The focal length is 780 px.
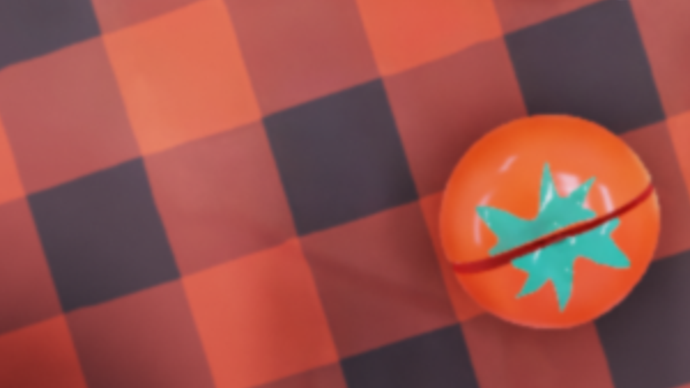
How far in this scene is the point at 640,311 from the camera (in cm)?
23.6

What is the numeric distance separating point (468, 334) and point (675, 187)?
0.261ft

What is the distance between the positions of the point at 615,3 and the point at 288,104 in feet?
0.352

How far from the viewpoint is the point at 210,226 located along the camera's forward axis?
25.9cm

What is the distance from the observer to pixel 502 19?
0.789 feet

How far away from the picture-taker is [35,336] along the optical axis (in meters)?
0.269

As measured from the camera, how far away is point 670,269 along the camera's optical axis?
0.234 m

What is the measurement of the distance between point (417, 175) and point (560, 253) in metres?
0.063

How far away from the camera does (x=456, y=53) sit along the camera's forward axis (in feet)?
0.799

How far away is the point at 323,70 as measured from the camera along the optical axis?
251 mm

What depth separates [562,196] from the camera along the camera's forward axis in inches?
7.65

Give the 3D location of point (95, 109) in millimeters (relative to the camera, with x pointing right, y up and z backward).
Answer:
(-79, 27, -264)

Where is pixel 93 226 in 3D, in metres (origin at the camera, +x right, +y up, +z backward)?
(-0.080, -0.010, -0.265)

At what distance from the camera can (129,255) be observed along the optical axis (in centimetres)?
26.3

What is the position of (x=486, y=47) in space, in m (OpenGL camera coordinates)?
(0.045, 0.046, -0.242)
